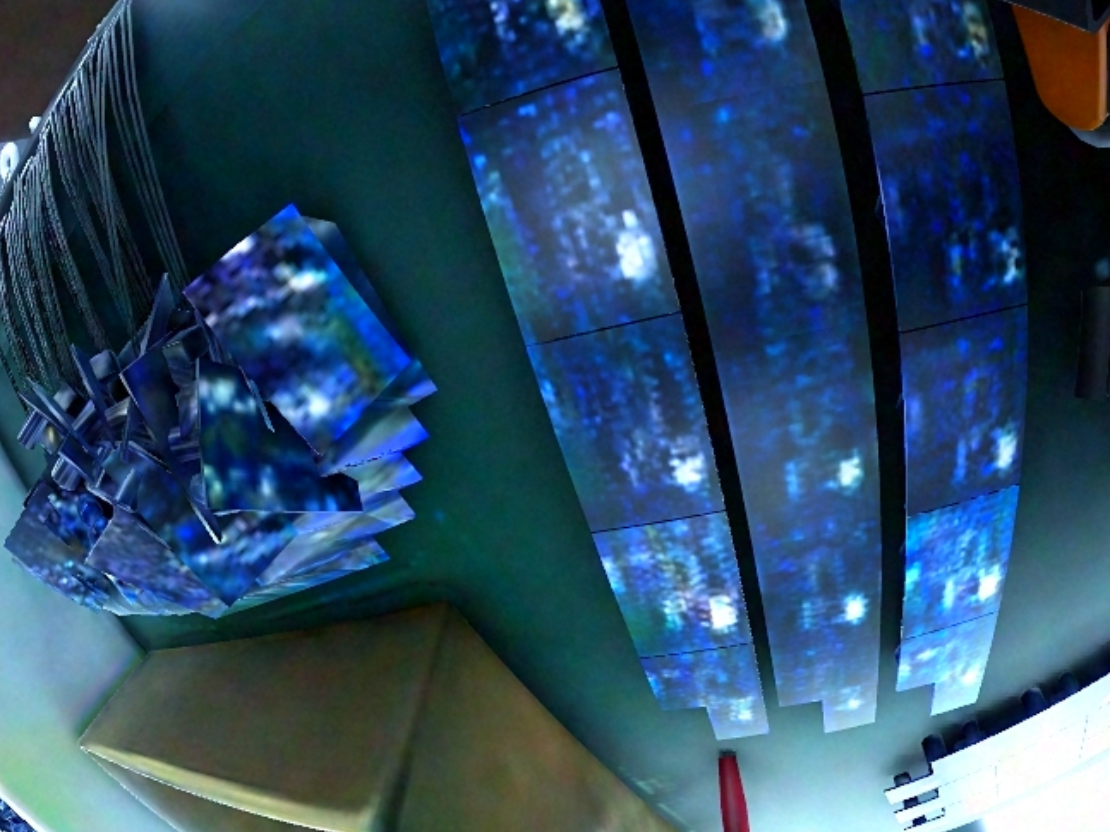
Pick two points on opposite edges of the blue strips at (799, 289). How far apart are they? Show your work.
True size ≈ 2.7 cm
Edges: (705, 311), (861, 275)
Apparent size = √((861 - 705)² + (311 - 275)²) = 160 px
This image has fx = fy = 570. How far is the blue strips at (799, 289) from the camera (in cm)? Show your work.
Depth = focal length · true size / apparent size = 570 · 2.7 / 160 = 9.6 cm
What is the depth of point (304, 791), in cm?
8.7
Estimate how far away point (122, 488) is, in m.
0.079
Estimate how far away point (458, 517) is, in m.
0.129
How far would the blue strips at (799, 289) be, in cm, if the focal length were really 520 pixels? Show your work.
Depth = focal length · true size / apparent size = 520 · 2.7 / 160 = 8.8 cm
